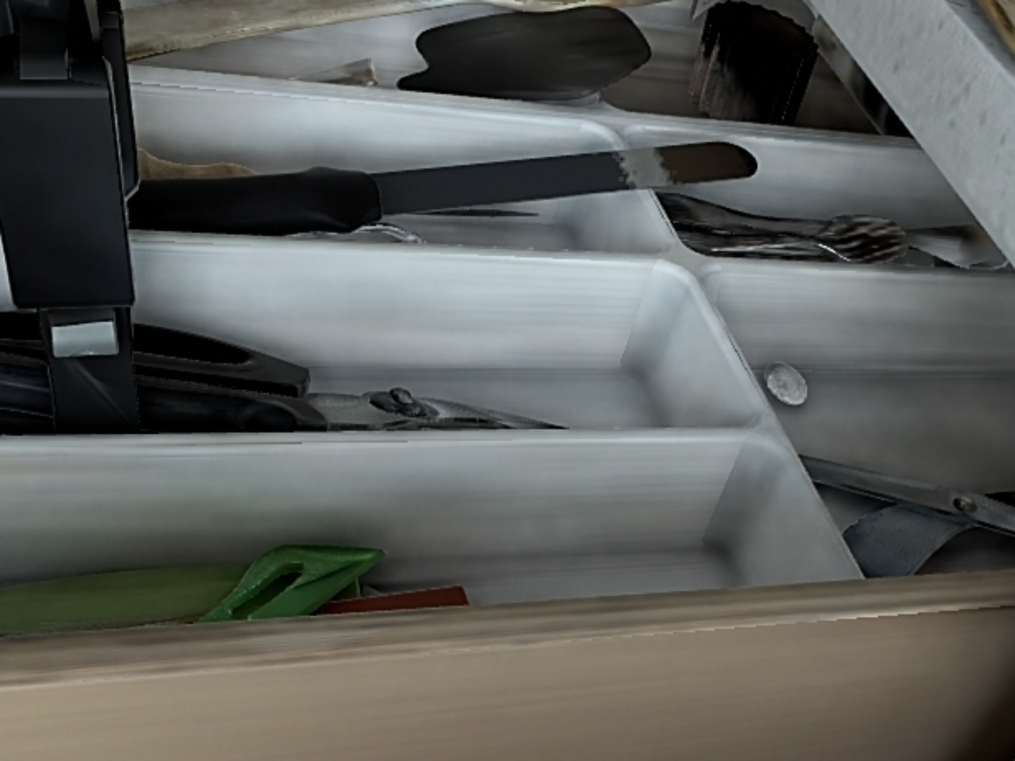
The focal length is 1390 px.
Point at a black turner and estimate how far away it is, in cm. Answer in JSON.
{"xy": [476, 55], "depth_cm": 56.6}
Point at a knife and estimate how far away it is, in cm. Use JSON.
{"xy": [380, 193], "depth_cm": 47.9}
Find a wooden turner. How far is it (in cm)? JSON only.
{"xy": [197, 27], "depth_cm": 52.8}
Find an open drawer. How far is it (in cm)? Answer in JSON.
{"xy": [423, 720], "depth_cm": 30.7}
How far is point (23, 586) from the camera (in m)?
0.369
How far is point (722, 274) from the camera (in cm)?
50.7
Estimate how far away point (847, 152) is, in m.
0.602
